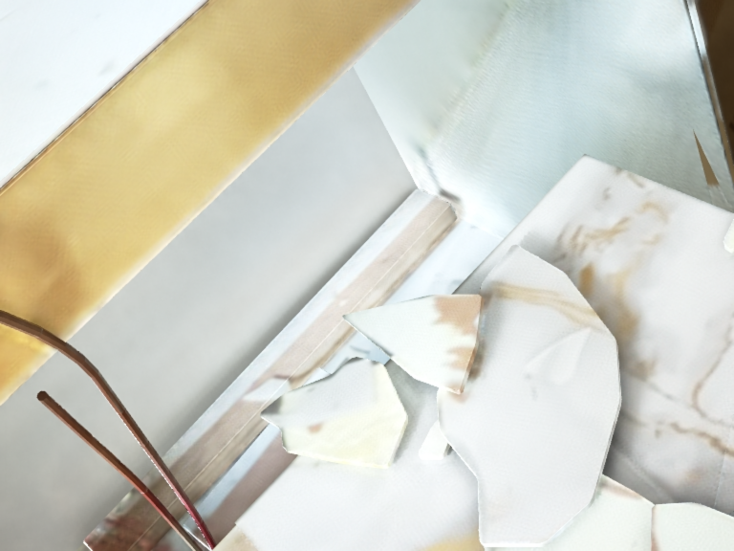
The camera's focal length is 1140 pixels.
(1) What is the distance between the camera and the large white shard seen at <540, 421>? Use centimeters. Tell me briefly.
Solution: 35.5 cm.
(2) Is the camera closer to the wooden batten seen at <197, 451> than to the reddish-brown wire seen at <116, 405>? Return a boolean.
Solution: false
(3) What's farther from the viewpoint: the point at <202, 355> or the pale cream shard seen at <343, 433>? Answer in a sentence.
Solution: I think the point at <202, 355>.
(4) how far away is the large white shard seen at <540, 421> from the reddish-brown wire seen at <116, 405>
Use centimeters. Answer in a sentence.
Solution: It comes to 13.7 cm.
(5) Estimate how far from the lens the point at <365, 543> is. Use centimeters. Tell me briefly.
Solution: Looks like 35.9 cm.
